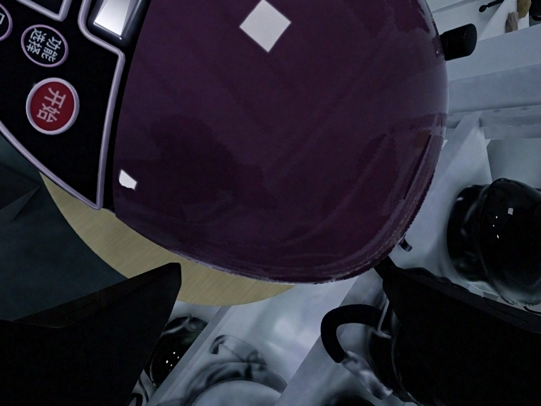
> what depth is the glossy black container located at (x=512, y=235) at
Around 679 millimetres.
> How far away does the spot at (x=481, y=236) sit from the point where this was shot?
Around 712 millimetres.
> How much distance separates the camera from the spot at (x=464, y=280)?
Around 891 millimetres.
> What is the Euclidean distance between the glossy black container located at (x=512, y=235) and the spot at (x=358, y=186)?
Around 784 millimetres.
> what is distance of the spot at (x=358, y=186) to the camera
Around 173 millimetres.
